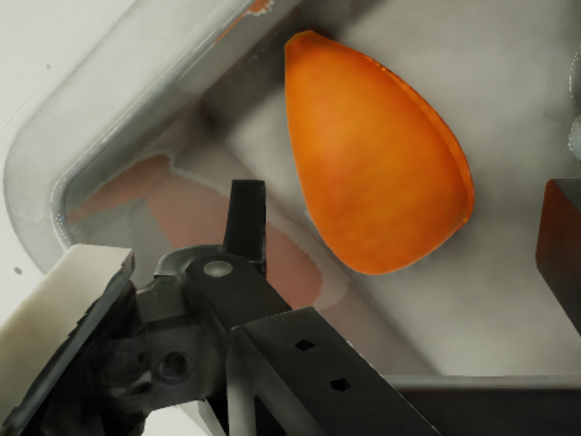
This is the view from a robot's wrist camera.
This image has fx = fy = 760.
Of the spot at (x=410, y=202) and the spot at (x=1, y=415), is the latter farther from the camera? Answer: no
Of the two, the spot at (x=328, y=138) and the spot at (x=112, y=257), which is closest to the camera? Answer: spot at (x=112, y=257)
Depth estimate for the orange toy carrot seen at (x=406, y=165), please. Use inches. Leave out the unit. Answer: 8.0
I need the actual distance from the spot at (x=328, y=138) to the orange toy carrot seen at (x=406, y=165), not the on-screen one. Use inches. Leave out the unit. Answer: 0.9
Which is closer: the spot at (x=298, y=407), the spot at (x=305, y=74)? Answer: spot at (x=298, y=407)
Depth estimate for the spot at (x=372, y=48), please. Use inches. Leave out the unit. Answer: 8.0
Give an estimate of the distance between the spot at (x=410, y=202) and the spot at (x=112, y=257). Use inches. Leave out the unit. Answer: 4.2
